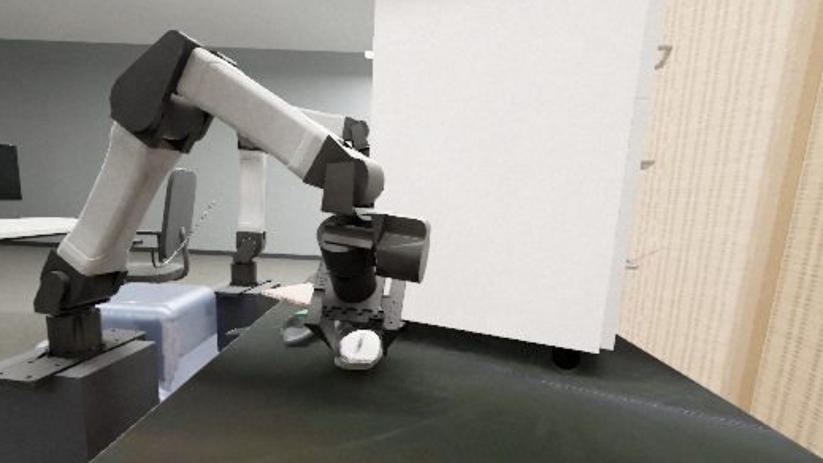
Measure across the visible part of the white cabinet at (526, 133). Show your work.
Real size ≈ 38.9 cm
Endpoints: (371, 118), (643, 145)
Apparent size = √((643 - 371)² + (145 - 118)²) = 273 px
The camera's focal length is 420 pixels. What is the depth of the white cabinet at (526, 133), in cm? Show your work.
Depth = focal length · real size / apparent size = 420 · 38.9 / 273 = 59.8 cm
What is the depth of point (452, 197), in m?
0.643
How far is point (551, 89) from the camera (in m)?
0.563
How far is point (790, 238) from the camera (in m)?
0.986
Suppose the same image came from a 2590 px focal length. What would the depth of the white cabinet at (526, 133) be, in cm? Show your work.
Depth = focal length · real size / apparent size = 2590 · 38.9 / 273 = 369.1 cm
